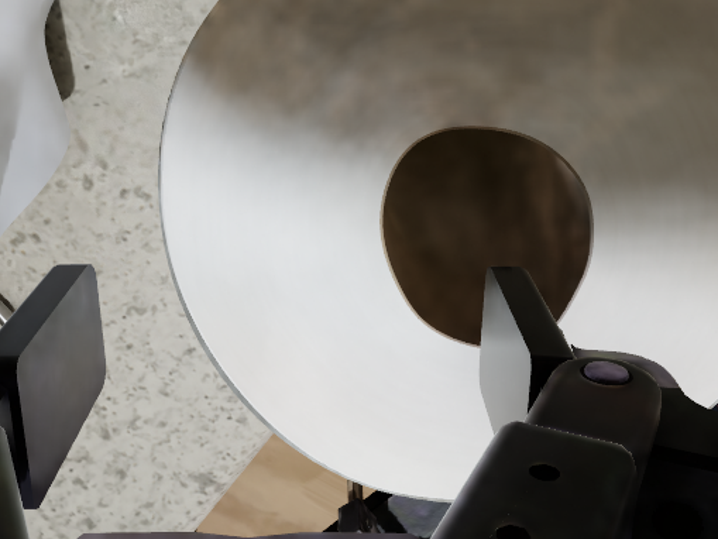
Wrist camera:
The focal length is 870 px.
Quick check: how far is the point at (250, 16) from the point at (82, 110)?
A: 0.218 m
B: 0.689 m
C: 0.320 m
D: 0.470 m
C
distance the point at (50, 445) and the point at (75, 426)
0.012 m
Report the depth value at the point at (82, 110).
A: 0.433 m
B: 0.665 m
A
